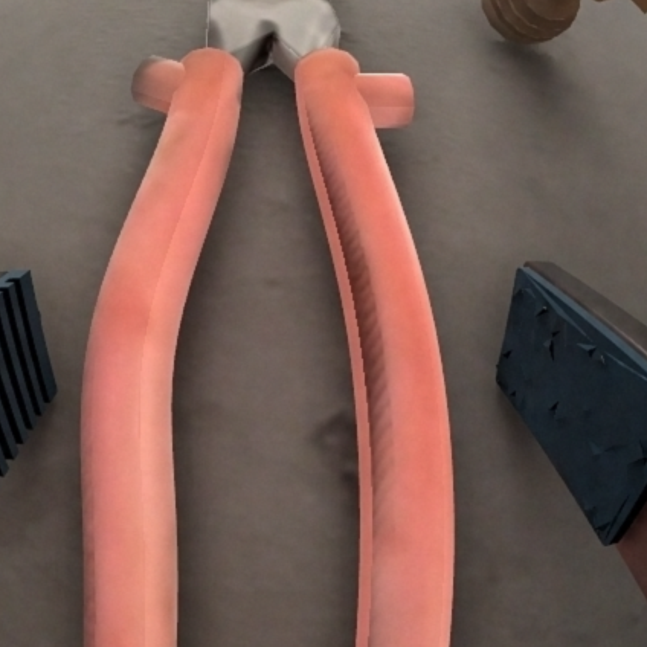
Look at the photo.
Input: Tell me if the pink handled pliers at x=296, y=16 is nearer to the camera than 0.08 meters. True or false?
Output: false
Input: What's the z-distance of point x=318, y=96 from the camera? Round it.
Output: around 0.09 meters
